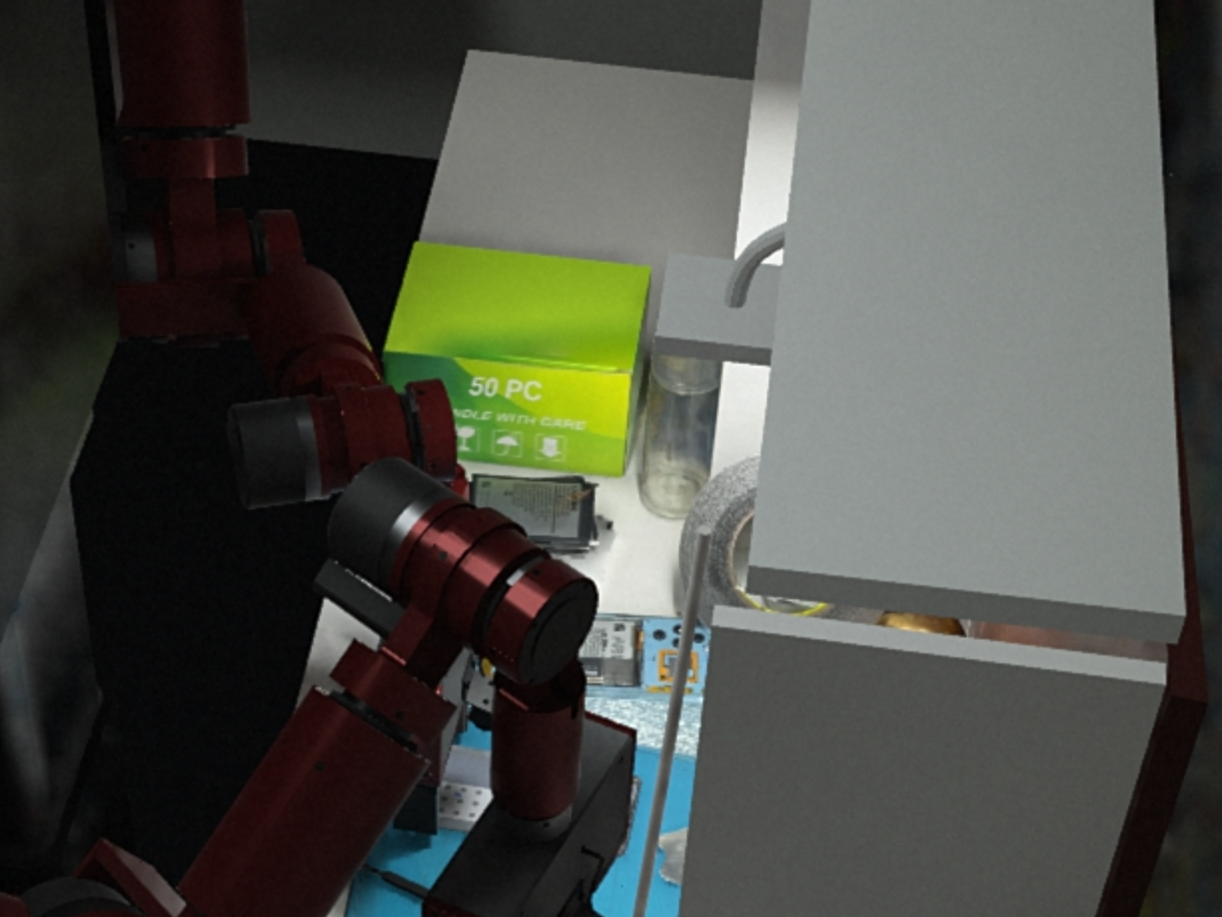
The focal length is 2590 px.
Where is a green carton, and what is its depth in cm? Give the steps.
Pixel: (524, 360)
Endpoints: (385, 344), (642, 373)
Size in the image = √((642 − 385)² + (373 − 344)²) = 259 px
True size ≈ 18.1 cm
Distance = focal length × true size / size in the image = 2590 × 18.1 / 259 = 181.0 cm
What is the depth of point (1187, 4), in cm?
172.1
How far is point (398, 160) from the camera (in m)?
3.393
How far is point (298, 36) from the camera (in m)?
3.288
